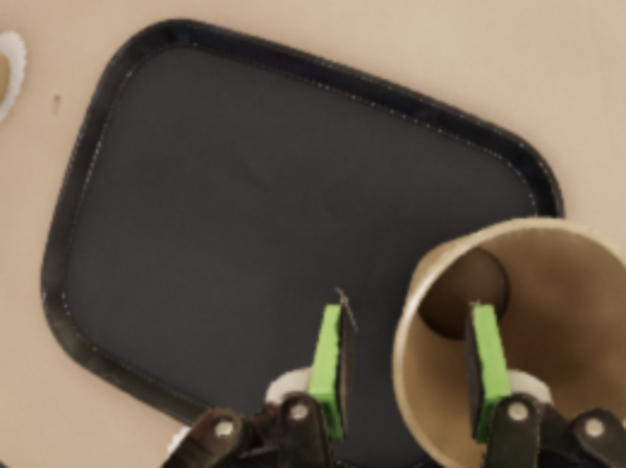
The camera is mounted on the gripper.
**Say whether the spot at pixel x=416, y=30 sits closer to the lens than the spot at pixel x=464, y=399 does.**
no

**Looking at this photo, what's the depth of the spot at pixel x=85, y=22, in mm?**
~329 millimeters

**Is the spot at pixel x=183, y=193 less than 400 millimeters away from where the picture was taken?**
yes

